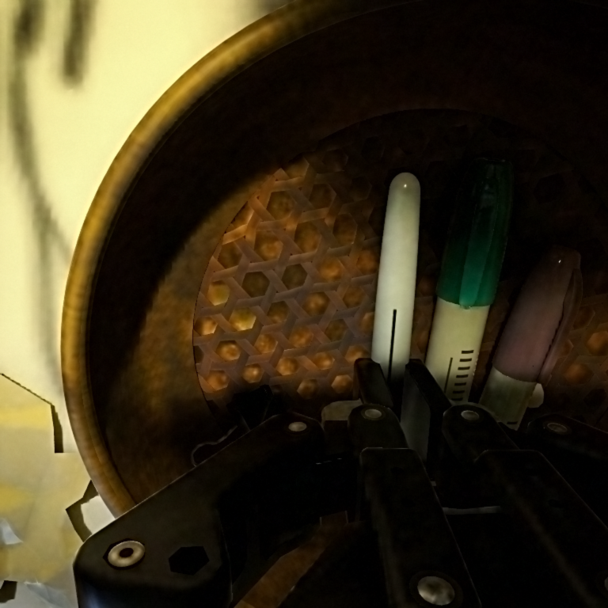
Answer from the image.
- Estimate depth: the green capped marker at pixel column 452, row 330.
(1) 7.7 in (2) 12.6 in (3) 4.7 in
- (1)
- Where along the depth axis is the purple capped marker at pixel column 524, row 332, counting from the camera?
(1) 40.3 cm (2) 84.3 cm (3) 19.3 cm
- (3)
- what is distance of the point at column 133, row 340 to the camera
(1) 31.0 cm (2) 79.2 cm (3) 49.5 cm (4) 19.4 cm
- (4)
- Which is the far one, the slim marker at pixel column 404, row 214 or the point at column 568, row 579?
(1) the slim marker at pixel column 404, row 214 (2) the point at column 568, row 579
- (1)
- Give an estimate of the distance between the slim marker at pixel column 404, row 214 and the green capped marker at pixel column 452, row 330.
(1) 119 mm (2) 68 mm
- (2)
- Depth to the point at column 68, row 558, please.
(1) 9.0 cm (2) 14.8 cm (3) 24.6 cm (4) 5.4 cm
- (3)
